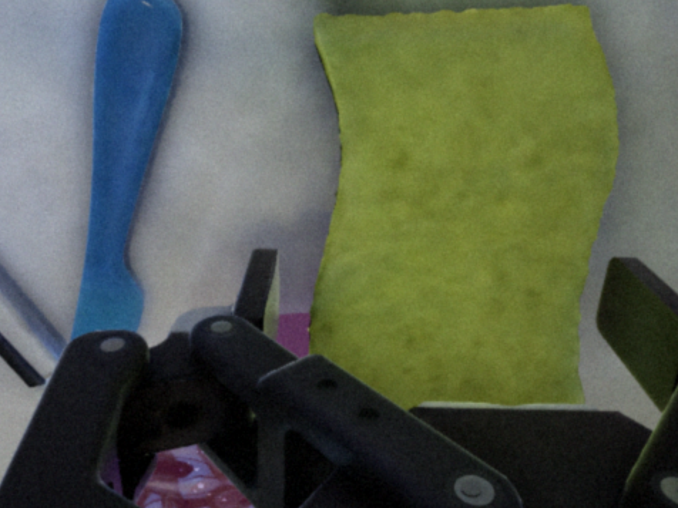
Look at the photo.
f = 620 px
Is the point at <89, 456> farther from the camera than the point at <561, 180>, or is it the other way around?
the point at <561, 180>
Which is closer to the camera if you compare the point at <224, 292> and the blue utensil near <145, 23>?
the blue utensil near <145, 23>
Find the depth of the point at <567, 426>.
about 3.8 inches
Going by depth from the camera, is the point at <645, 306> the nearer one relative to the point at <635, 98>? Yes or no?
yes
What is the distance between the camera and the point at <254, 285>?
about 5.3 inches
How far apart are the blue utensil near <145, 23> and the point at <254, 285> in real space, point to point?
about 3.2 inches
